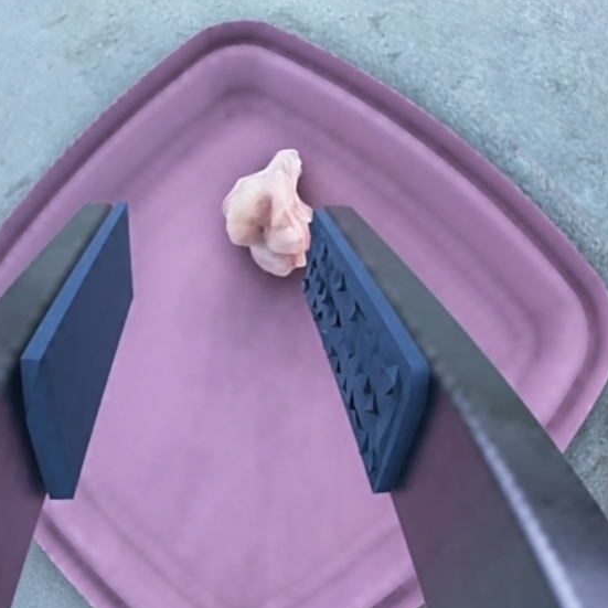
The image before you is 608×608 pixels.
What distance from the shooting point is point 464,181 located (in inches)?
5.27

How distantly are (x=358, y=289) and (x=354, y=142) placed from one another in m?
0.097

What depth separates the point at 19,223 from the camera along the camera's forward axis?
0.469 ft

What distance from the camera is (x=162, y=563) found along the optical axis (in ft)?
0.432

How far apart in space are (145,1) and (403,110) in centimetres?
12.4

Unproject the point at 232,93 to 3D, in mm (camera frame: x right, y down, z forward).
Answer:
(-23, -72, 155)

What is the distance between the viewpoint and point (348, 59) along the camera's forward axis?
0.159 meters

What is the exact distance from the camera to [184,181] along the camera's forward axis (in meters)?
0.153

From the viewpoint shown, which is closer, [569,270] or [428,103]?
[569,270]

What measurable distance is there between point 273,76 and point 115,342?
0.363ft

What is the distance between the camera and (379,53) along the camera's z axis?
0.521 ft

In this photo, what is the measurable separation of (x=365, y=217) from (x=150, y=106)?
79 mm

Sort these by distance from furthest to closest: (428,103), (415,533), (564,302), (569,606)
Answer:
1. (428,103)
2. (564,302)
3. (415,533)
4. (569,606)

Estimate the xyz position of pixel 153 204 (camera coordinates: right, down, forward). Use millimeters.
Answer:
(-49, -33, 152)

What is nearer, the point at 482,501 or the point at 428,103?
the point at 482,501

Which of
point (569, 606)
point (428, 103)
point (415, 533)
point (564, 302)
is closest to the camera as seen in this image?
point (569, 606)

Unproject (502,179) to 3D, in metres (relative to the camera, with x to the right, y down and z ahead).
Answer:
(0.058, -0.034, 0.129)

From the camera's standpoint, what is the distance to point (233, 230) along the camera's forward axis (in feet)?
0.403

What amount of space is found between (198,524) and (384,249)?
0.106 m

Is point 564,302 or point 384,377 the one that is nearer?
point 384,377

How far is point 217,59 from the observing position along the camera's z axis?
147mm

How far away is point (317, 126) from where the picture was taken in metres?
0.151

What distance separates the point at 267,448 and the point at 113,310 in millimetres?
79
